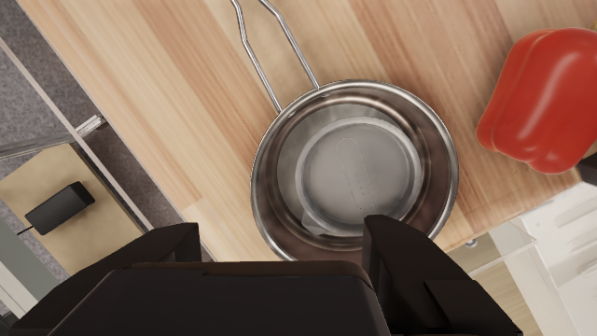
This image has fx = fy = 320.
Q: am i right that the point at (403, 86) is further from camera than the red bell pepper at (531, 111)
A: yes
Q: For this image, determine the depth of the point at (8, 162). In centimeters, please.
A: 81.7
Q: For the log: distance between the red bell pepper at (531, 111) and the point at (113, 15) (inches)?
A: 7.9
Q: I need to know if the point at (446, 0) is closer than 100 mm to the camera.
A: no
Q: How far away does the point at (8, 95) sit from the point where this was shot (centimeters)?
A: 77.4
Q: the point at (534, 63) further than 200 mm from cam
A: no
